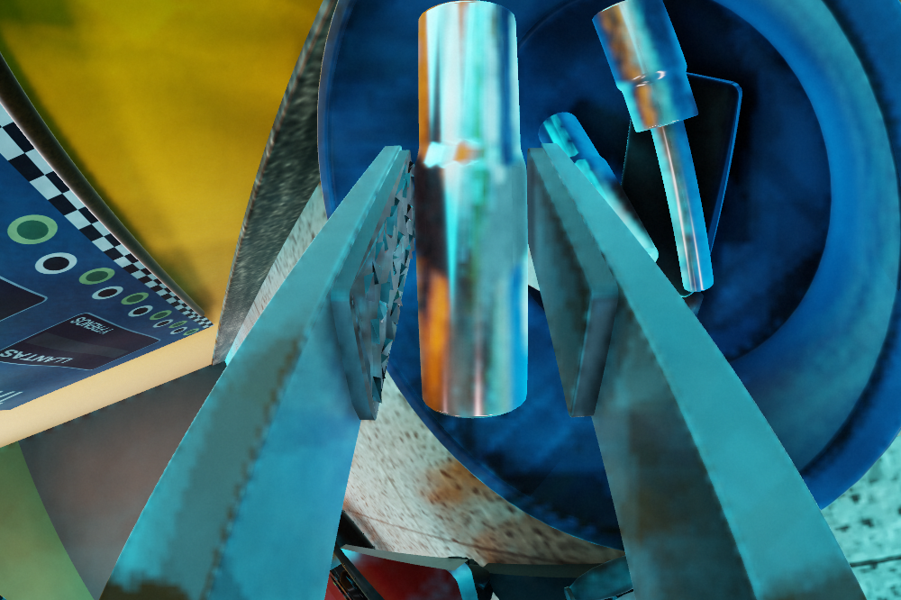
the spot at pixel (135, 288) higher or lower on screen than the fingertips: lower
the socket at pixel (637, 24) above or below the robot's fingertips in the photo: above
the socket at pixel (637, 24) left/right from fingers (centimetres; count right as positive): +5
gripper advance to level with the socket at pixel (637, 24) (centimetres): 5
